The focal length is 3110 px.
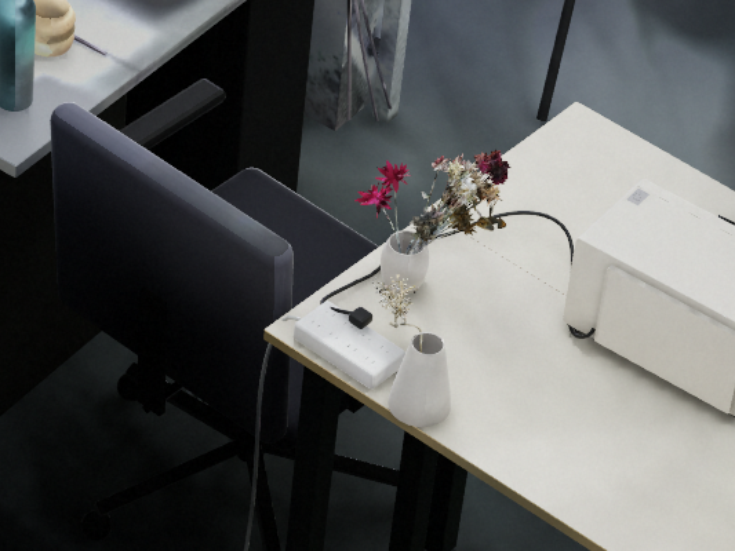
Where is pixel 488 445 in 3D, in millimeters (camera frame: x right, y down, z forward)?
(172, 242, 4412)

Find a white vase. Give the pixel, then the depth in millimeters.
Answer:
(414, 404), 4404 millimeters

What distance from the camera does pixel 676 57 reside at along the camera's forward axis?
6390 mm

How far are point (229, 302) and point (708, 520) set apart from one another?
81.5cm

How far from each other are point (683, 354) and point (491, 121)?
1784mm

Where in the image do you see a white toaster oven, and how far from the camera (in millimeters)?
(666, 274), 4437 millimeters

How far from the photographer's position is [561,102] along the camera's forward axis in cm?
624.8

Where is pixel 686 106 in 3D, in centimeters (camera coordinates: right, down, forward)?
(64.3, -34.1, 627.2)

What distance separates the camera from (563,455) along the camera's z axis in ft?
14.469

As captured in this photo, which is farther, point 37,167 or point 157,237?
point 37,167

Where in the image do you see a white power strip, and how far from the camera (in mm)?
(341, 346), 4489 mm

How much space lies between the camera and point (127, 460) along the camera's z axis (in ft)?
17.753

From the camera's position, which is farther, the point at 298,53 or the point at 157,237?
the point at 298,53

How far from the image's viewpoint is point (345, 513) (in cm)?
536.4

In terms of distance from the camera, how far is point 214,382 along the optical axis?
4824 mm

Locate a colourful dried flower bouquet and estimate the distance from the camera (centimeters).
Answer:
(468,183), 446.8 centimeters

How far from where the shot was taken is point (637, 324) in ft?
14.716

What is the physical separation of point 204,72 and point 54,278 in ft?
1.531

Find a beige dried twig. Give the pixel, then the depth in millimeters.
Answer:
(396,307), 4460 millimeters

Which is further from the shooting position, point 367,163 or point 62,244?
point 367,163

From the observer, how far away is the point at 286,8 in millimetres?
5491

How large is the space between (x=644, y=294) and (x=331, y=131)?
1766mm
